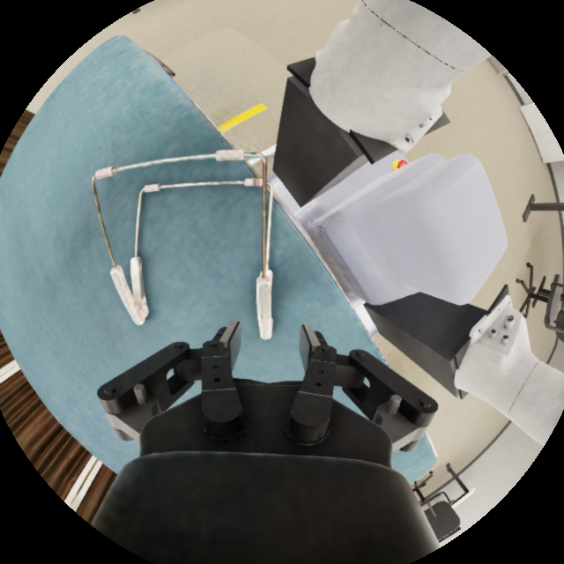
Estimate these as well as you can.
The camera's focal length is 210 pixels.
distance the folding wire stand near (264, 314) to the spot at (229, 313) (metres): 0.049
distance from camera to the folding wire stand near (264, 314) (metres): 0.196
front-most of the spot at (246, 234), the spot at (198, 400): spot at (198, 400)
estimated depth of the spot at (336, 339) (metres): 0.240
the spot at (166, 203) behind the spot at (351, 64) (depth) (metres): 0.083
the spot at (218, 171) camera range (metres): 0.195
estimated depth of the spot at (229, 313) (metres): 0.223
